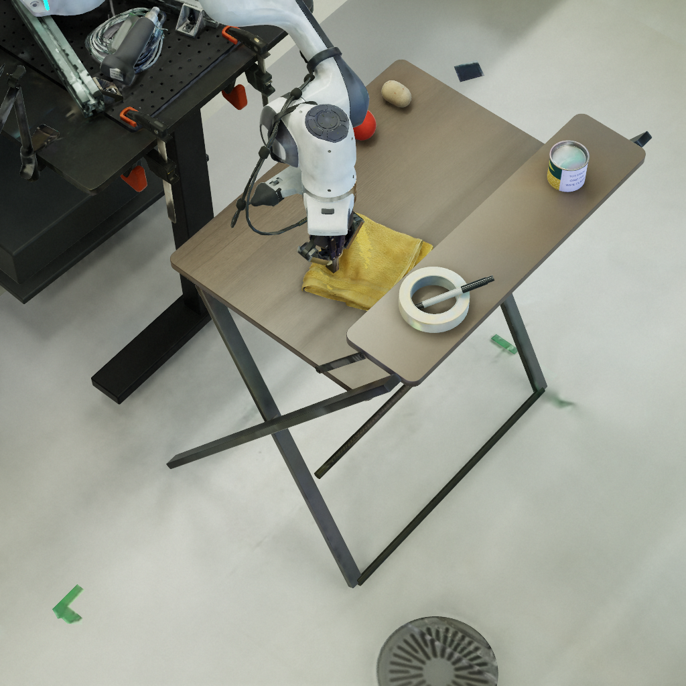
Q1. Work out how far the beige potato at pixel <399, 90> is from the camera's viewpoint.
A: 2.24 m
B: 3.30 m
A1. B

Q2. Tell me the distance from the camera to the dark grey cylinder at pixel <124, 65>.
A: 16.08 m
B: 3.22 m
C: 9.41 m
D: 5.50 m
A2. B

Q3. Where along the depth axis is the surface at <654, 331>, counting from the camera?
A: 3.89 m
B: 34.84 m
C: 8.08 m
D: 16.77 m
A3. A

